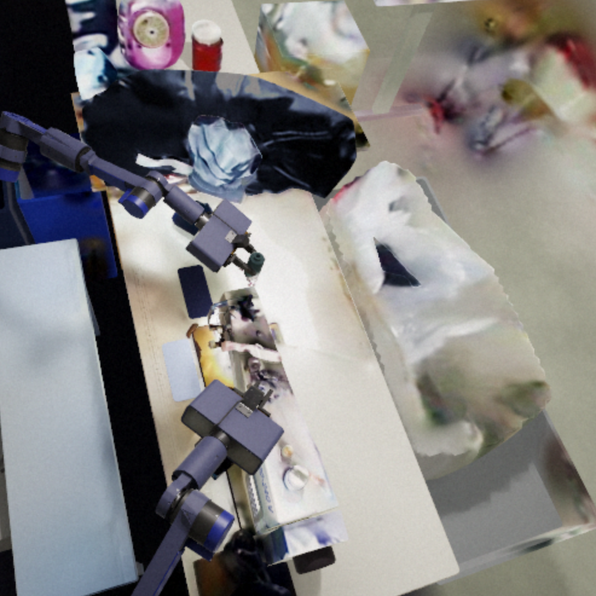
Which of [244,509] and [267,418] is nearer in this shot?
[267,418]

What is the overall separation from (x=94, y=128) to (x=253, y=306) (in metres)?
0.83

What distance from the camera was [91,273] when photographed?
2072 mm

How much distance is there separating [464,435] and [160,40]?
1.40 metres

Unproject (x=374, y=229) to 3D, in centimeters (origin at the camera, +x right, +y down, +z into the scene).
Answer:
(23.1, -21.0, 165.1)

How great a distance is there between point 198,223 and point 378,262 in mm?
627

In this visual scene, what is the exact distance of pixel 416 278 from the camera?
1.61 meters

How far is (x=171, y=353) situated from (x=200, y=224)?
1.087 feet

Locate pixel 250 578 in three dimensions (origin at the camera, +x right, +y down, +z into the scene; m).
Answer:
(-0.098, 0.579, 1.094)

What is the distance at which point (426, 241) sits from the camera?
1659 millimetres

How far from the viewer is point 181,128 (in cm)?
156.0

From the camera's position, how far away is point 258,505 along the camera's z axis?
3.337 ft

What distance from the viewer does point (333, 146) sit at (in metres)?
1.66

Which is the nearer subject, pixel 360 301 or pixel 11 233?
pixel 360 301

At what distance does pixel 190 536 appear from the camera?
702mm

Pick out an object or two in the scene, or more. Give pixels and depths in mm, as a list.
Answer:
- flat brown panel (217,582): 1078 mm
- black cloth (140,105): 1599 mm

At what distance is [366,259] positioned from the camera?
158.5cm

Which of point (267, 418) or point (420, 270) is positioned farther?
point (420, 270)
